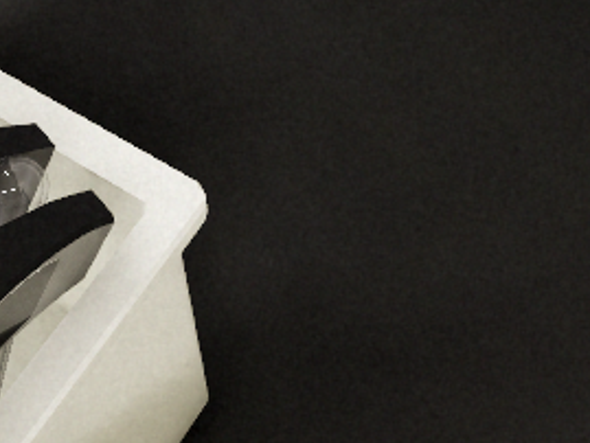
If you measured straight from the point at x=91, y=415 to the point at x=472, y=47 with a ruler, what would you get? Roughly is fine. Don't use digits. Eight inches
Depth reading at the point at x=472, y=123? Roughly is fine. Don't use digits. Fourteen inches
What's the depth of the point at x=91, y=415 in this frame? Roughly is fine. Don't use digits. Eight inches
